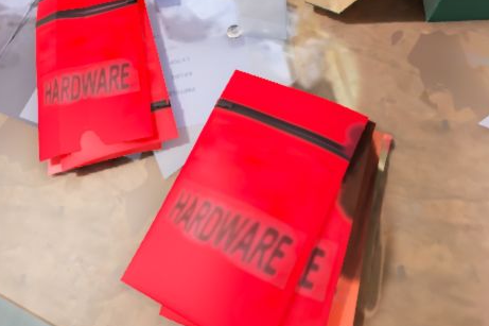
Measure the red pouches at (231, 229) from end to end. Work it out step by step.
Real span ≈ 19.9 cm
Edge pixels: (191, 322), (292, 88)
Apparent span = √((292 − 191)² + (322 − 88)²) = 255 px
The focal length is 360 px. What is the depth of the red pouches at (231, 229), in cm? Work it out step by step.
Depth = focal length × real span ÷ apparent span = 360 × 19.9 ÷ 255 = 28.1 cm
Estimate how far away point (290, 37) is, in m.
0.374
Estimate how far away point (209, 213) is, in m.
0.271
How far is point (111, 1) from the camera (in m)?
0.390
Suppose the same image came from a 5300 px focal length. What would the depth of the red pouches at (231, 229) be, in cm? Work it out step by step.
Depth = focal length × real span ÷ apparent span = 5300 × 19.9 ÷ 255 = 413.6 cm
